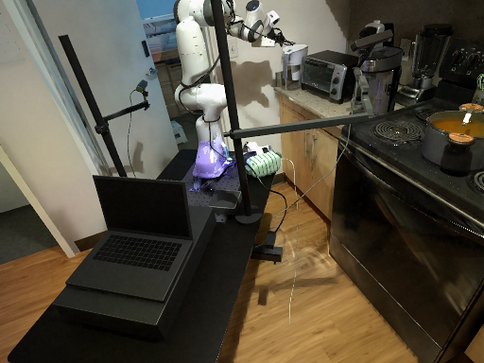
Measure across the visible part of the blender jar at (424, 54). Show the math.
True size: about 16.0 cm
Edges: (410, 51), (442, 59)
Size in pixels = sqrt((442 - 410)^2 + (59 - 51)^2) = 33 px
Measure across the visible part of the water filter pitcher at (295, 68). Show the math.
True size: about 25.0 cm
Edges: (295, 51), (295, 90)
Size in pixels = 90 - 51 = 39 px
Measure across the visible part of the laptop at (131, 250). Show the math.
True size: about 35.4 cm
Edges: (123, 295), (145, 178)
Size in pixels = sqrt((145 - 123)^2 + (295 - 178)^2) = 119 px
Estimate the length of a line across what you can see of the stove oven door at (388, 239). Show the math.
True size: about 74.9 cm
Edges: (332, 205), (478, 293)
Size in pixels = sqrt((478 - 332)^2 + (293 - 205)^2) = 170 px
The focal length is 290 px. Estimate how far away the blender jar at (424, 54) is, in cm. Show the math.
Depth = focal length * true size / size in pixels = 290 * 16.0 / 33 = 140.6 cm
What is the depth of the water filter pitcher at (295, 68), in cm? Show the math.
Depth = focal length * true size / size in pixels = 290 * 25.0 / 39 = 185.9 cm
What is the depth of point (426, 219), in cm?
107.3
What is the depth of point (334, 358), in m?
1.426
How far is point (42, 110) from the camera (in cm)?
166.7
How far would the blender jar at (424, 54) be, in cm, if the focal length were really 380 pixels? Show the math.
Depth = focal length * true size / size in pixels = 380 * 16.0 / 33 = 184.2 cm
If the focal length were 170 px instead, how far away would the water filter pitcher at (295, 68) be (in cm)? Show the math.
Depth = focal length * true size / size in pixels = 170 * 25.0 / 39 = 109.0 cm
